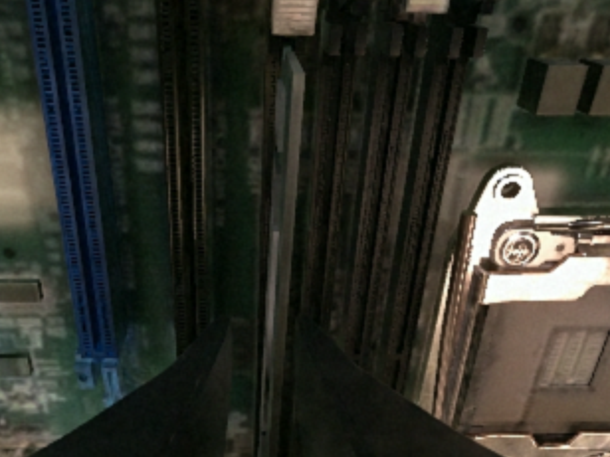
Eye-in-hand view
- proximity winner the spot at (527, 135) vs the ram stick at (286, 218): the ram stick at (286, 218)
- the spot at (125, 370) depth value: 13.0cm
- the spot at (500, 246) camera depth: 12.1cm
- distance from camera to the spot at (494, 232): 12.1cm
- estimated depth of the spot at (236, 220): 11.5cm
- distance the spot at (494, 232) to the ram stick at (286, 218): 6.2cm
- estimated depth of the spot at (224, 4): 9.5cm
